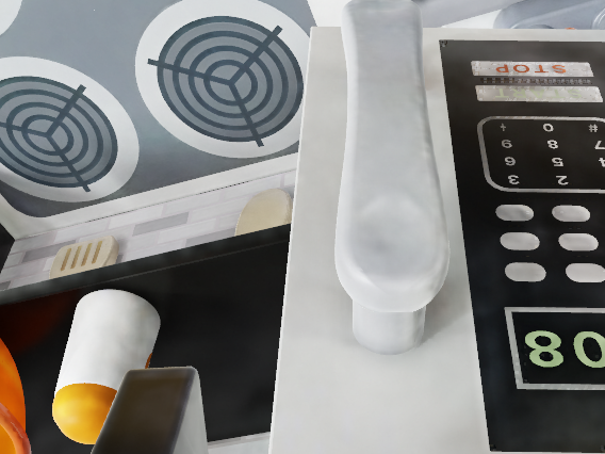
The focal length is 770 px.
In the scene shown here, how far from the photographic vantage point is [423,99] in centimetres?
15.0

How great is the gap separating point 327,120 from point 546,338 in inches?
3.23

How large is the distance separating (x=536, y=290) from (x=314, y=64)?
3.79 inches

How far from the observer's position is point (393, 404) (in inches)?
5.22

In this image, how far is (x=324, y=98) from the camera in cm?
20.3

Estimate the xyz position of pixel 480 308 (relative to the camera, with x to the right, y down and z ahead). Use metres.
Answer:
(0.035, 0.016, 0.148)

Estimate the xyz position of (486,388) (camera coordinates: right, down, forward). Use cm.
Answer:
(3.3, 2.9, 13.4)

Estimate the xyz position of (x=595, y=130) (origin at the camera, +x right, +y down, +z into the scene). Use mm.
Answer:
(73, -24, 189)

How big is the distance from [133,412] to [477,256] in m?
0.10

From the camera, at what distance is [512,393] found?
0.13 metres

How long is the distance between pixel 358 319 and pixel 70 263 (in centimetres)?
43.1

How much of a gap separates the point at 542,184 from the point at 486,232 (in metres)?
0.02

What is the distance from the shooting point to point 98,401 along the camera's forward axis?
0.921ft

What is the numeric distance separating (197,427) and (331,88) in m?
0.14

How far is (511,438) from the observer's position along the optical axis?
12.6cm

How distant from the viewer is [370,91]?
15.2cm

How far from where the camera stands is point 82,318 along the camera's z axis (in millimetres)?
307

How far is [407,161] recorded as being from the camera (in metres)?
0.14
